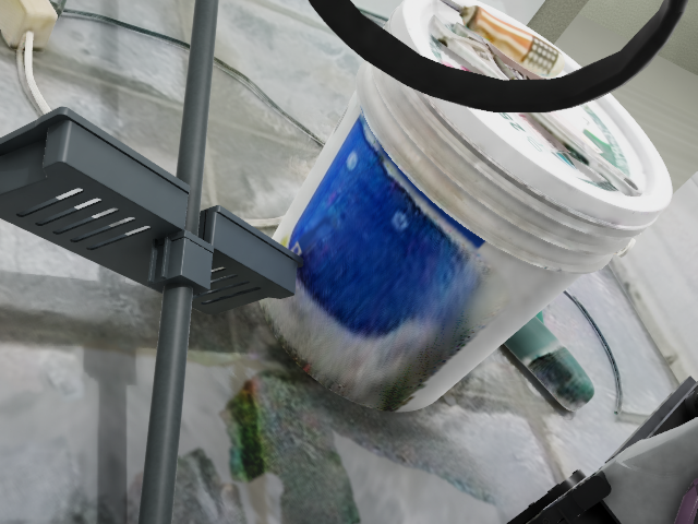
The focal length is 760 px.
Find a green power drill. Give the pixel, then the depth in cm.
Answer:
[572, 391], 95.0 cm

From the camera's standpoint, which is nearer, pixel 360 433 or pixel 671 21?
pixel 671 21

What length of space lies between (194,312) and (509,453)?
39.4 cm

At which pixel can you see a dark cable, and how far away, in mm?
(58, 10), 967 mm

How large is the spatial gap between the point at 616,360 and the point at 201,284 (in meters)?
0.764

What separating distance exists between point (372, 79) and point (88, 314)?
33.6 centimetres

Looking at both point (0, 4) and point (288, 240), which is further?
point (0, 4)

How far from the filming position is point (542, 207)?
0.603 metres

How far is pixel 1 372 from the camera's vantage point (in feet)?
2.013

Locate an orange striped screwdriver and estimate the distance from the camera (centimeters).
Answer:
(528, 58), 74.8 centimeters

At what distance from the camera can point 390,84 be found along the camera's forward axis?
0.649 meters

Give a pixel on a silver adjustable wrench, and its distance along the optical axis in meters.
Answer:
[598, 162], 0.656 meters

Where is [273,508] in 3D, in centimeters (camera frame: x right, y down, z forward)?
(-6.6, 21.3, 65.9)

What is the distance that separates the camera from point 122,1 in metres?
1.105

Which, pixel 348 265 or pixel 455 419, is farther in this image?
pixel 455 419

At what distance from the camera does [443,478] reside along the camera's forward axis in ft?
2.590

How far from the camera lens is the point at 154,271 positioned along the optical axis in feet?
1.962

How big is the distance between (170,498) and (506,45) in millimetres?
514

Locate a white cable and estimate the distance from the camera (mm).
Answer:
[35,93], 845 mm

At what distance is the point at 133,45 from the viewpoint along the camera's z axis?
3.417ft

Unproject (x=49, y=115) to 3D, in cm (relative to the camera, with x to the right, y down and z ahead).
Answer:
(-20.6, -10.1, 52.3)

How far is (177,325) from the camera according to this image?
57.6 centimetres
